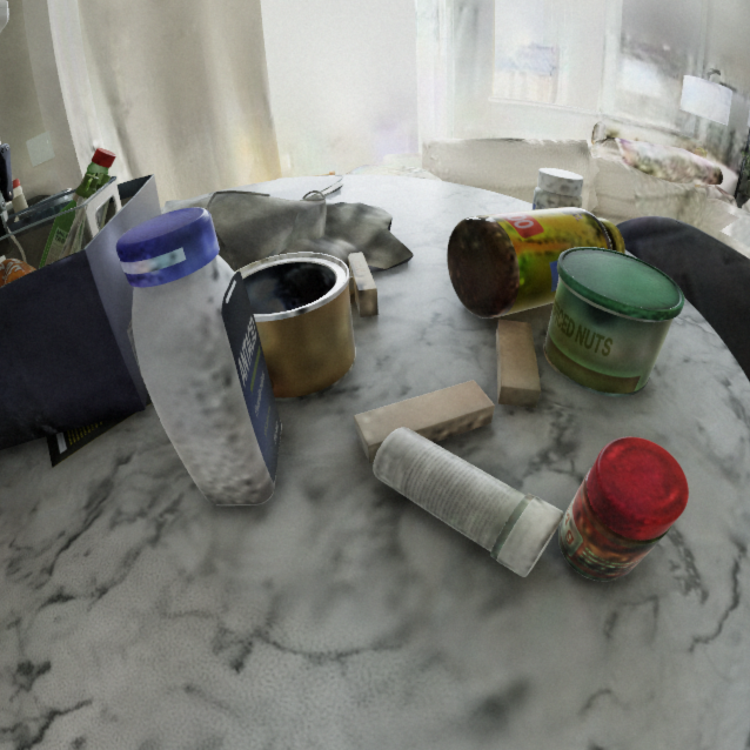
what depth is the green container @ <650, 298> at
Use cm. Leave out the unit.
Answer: 21.0
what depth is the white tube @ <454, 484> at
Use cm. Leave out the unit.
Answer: 17.5
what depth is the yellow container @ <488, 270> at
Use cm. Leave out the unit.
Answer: 27.7
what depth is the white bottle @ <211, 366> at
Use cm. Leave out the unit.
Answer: 14.1
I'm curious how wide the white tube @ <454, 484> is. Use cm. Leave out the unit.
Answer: 2.8
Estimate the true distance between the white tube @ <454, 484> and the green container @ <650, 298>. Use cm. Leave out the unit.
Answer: 17.0
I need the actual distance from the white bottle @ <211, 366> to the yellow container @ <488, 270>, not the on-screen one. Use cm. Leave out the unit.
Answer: 21.0
